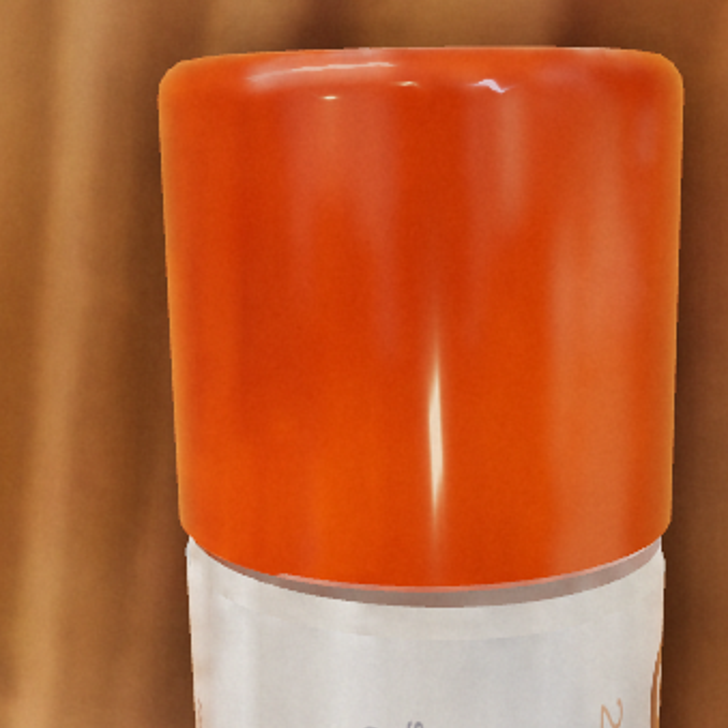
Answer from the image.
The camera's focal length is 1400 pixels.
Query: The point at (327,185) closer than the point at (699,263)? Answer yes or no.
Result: Yes.
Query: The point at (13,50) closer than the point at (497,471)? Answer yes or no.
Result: No.
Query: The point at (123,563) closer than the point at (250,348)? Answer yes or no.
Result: No.
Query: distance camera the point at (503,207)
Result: Approx. 2.3 inches.
